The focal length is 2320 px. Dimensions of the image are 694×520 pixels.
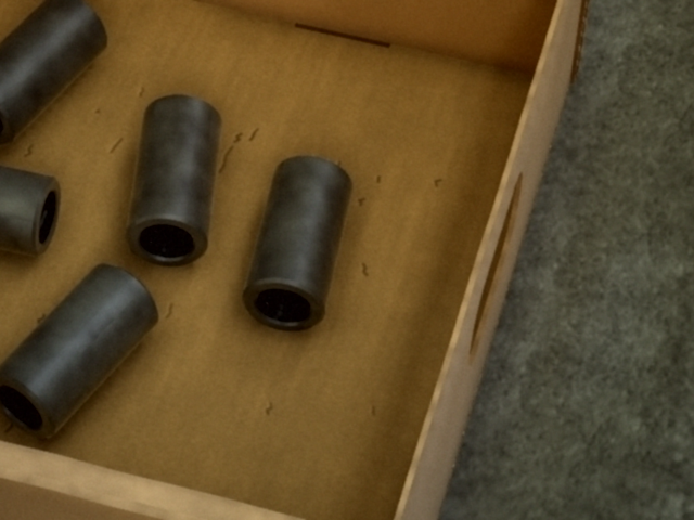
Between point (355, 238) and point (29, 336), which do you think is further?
point (355, 238)

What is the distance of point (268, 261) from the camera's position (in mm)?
488

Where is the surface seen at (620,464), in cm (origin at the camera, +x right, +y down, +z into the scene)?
(5.7, 4.2, 48.2)

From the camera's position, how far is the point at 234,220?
0.517 metres

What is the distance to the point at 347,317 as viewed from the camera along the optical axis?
1.642ft

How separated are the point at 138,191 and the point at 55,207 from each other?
0.021 meters

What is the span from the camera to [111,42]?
1.804 feet

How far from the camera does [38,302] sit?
501 mm

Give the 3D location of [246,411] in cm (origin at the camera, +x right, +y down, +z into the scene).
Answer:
(-2.1, 3.2, 48.5)

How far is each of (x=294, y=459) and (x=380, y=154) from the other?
8.6 centimetres

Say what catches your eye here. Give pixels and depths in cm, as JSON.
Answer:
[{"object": "dark grey sleeve", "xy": [36, 388], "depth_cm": 46.6}]

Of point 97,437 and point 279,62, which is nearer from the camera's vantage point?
point 97,437

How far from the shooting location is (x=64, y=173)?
524 mm

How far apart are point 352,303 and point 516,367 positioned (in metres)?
0.038

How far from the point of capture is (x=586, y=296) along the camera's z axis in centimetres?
51.0

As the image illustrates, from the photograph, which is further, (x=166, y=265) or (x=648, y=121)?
(x=648, y=121)

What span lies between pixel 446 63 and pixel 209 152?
7.0 cm

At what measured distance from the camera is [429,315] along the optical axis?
50.2 centimetres
